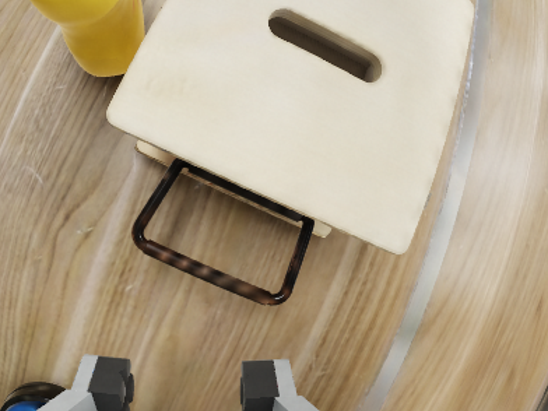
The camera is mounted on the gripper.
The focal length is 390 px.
i need the depth for the spot at (116, 285) Roughly 27.0 cm from the viewpoint.
i need the depth for the drawer handle near (202, 273) 21.5 cm from the camera.
For this image, determine the depth of the wooden box near (382, 144). It's 17.5 cm away.
If you stretched a string from the drawer handle near (202, 273) straight to the wooden box near (382, 144), how long would it be? Roughly 11.8 cm.
Is the spot at (234, 242) nearer to the point the photo was taken from than the spot at (84, 62)? No.
From this vantage point, how far off is the spot at (63, 10)? Its depth is about 14.9 cm.
